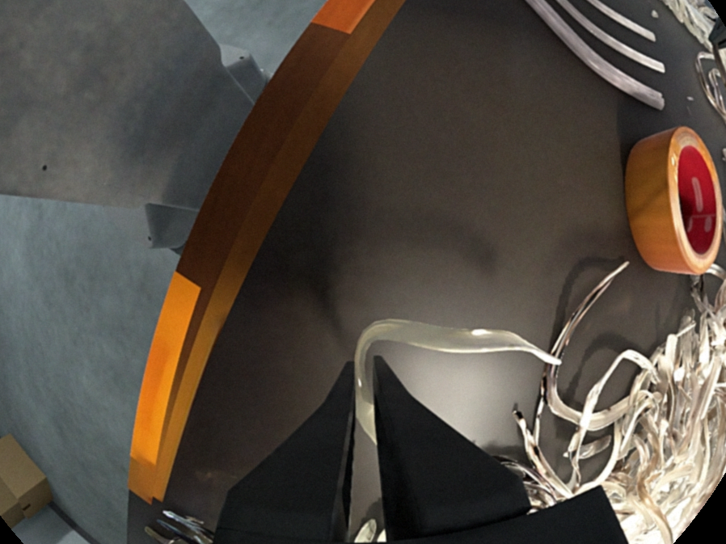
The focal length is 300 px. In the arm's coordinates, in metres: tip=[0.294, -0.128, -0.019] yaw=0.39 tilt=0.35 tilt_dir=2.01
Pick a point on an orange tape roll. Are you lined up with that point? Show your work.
Orange tape roll: at (669, 235)
Where the gripper would land: (363, 336)
Offset right in the picture ≈ 0.189 m
Offset up in the picture ≈ 0.050 m
Picture right, in the arm's axes = (cos(yaw), sin(yaw)) = (cos(0.39), sin(0.39)) = (0.925, 0.380)
Picture up, in the arm's axes = (-sin(yaw), cos(yaw)) = (-0.380, 0.925)
Move = offset right × picture right + offset up × picture up = 0.189 × (0.925, 0.380) + 0.050 × (-0.380, 0.925) = (0.156, 0.118) m
Target = tip + move = (0.294, -0.128) + (0.156, 0.118) = (0.450, -0.010) m
Distance to move = √(0.156² + 0.118²) = 0.196 m
Lined up (within 0.02 m)? 0.196 ≥ 0.02, so no
